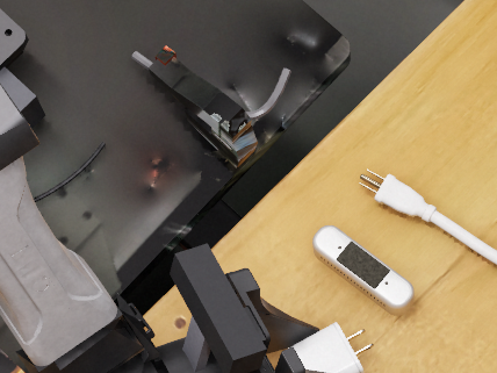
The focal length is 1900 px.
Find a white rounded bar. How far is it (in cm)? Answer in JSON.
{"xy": [393, 295], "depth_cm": 142.9}
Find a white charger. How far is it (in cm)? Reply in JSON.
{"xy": [324, 343], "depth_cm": 142.1}
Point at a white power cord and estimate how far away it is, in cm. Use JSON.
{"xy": [409, 198], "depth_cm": 145.5}
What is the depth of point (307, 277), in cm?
146.6
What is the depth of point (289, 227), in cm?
147.8
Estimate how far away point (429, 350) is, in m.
1.44
